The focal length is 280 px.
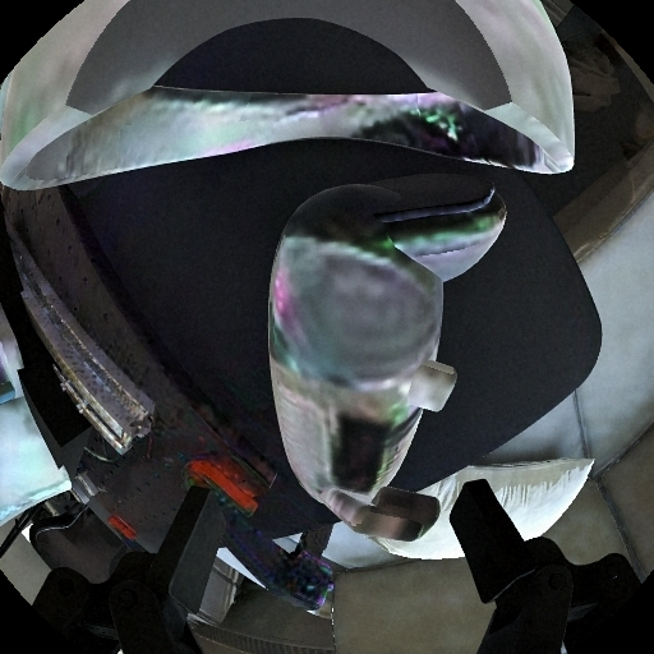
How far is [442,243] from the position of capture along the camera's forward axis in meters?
0.045

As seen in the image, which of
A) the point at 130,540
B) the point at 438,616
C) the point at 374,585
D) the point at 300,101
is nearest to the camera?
the point at 300,101

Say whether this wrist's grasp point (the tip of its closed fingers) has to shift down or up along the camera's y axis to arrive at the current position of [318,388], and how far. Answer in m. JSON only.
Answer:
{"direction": "up", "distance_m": 0.043}

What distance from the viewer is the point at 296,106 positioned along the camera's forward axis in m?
0.070

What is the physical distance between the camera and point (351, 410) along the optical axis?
5.6 centimetres

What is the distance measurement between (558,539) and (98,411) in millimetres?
882

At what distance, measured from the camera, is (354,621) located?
1.731ft

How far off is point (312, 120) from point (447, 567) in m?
0.927

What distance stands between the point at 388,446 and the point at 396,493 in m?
0.018

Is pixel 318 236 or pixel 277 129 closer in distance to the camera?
pixel 318 236

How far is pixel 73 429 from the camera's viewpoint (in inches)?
3.67

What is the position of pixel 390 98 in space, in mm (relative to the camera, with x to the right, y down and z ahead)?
(19, -67, 62)

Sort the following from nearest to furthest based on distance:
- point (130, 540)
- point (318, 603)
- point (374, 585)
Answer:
point (318, 603) → point (130, 540) → point (374, 585)

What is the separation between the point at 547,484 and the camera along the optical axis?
343mm

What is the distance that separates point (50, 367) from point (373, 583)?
0.978m

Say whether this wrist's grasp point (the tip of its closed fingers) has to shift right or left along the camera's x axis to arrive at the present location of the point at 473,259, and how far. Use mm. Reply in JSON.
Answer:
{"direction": "right", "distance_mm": 26}

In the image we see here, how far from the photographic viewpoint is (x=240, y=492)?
114 mm

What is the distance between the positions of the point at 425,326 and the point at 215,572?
6.175ft

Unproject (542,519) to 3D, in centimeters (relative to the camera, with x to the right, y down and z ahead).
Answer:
(39.9, 35.6, 32.1)

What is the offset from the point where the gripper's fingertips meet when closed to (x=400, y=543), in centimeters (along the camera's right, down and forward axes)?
(13.3, 35.0, 31.8)

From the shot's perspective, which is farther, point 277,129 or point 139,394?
point 139,394

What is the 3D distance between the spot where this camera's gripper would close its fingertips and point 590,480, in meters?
0.858

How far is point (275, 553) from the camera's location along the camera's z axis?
11.0 cm

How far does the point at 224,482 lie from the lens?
11.1cm

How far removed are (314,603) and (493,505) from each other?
4.67 inches

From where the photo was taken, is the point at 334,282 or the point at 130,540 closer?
the point at 334,282

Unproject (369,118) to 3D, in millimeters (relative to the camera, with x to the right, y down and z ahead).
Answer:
(13, -63, 68)
